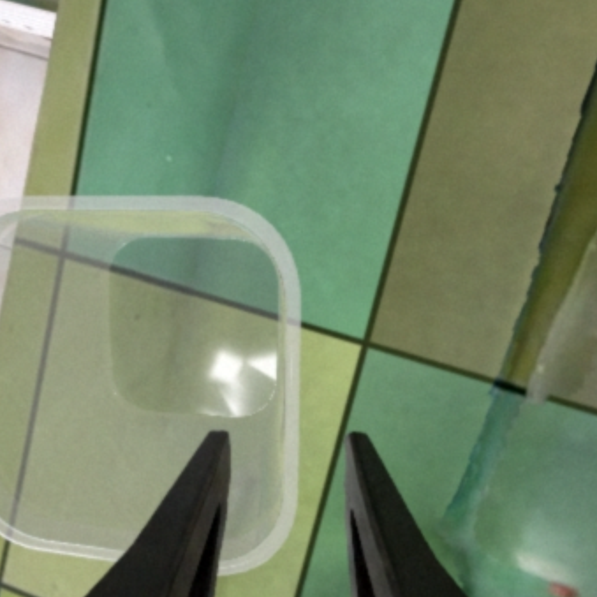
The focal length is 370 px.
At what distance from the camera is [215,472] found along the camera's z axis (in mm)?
83

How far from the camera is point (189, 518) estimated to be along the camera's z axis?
71 mm

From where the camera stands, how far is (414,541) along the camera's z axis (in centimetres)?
6.9

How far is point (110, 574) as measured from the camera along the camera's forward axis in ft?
0.196

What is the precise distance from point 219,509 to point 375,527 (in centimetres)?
3.8

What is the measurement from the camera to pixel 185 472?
8.2cm

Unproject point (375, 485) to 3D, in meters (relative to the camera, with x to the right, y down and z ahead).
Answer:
(0.014, 0.033, 0.081)

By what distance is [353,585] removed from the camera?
91mm

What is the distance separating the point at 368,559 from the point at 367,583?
0.67 inches

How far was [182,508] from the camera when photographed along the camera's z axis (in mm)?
73

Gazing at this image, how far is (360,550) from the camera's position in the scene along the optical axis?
0.293ft

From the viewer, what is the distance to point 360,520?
0.265ft

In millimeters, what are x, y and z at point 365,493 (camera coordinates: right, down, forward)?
(12, 33, 79)

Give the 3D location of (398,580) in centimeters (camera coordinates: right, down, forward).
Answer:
(1.4, 3.8, 6.3)

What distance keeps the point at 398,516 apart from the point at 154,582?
0.135 ft
